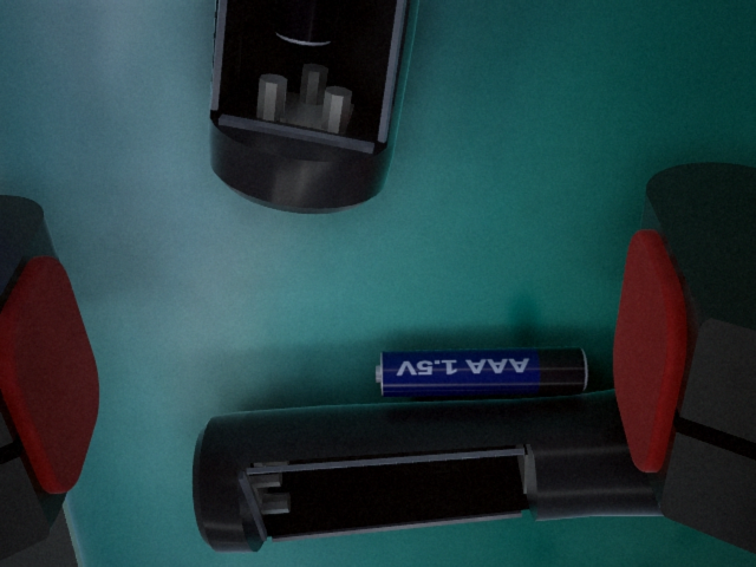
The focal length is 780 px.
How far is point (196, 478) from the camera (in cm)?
15.9
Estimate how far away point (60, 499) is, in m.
0.126
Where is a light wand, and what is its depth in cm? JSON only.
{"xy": [547, 468], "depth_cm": 15.6}
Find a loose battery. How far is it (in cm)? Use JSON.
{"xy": [539, 363], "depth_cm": 16.3}
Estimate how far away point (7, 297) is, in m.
0.113
